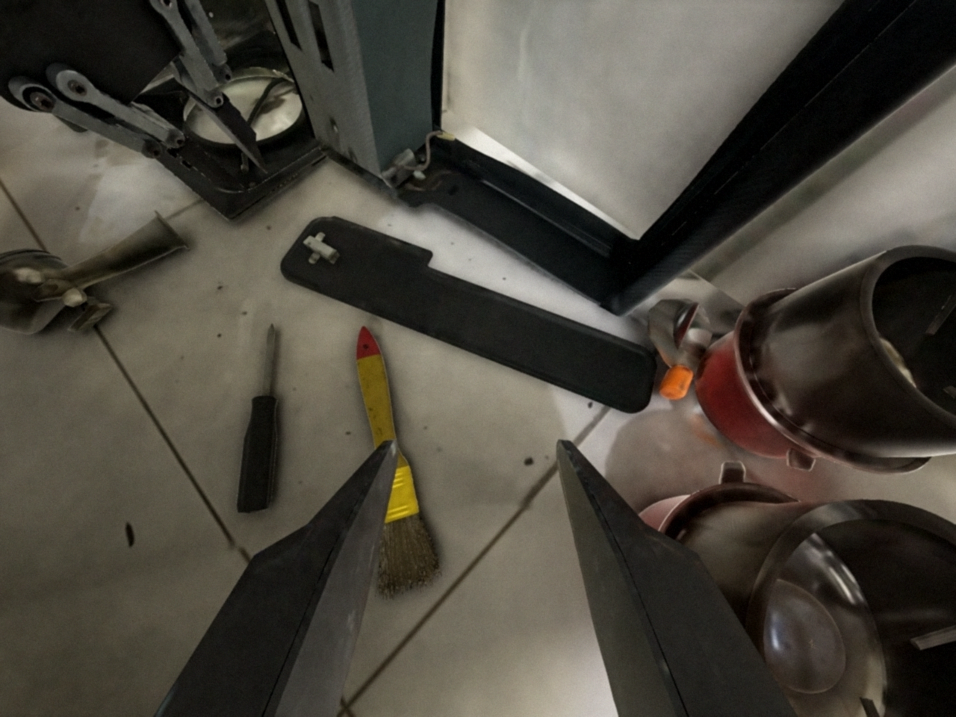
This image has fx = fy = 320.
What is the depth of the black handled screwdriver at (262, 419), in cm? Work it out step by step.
Actual size ~ 13.8 cm
Edges: (252, 513), (273, 325)
Size in pixels = sqrt((273 - 252)**2 + (513 - 325)**2) = 189 px
Depth = focal length * actual size / size in pixels = 320 * 13.8 / 189 = 23.4 cm
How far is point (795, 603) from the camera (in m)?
0.151
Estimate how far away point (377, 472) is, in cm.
6.6
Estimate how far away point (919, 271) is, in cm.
18.6
